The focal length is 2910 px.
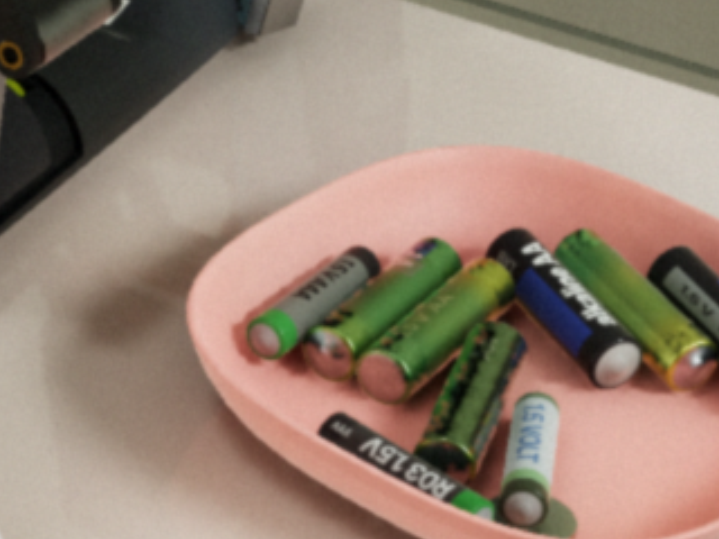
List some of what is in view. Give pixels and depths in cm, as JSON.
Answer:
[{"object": "green battery", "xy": [448, 443], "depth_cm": 60.9}]

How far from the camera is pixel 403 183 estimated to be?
2.266ft

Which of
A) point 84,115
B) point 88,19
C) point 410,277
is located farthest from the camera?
point 84,115

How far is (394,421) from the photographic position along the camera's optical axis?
2.088 ft

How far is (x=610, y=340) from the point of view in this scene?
2.126 ft

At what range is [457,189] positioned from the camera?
69.8 centimetres

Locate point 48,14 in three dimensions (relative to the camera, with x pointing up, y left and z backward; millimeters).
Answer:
(52, 64, -596)

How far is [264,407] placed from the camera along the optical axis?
59.8 cm

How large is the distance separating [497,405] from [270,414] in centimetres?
5.7

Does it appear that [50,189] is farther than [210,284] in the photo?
Yes

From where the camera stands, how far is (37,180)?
696 mm

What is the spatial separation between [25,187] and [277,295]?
0.240ft

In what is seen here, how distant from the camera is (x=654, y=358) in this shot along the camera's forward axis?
2.147 ft

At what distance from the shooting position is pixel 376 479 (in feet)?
1.917

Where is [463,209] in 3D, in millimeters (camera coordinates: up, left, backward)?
(14, -25, -698)

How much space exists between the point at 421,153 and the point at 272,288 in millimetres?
57

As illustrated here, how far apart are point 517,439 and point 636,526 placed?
0.102 feet
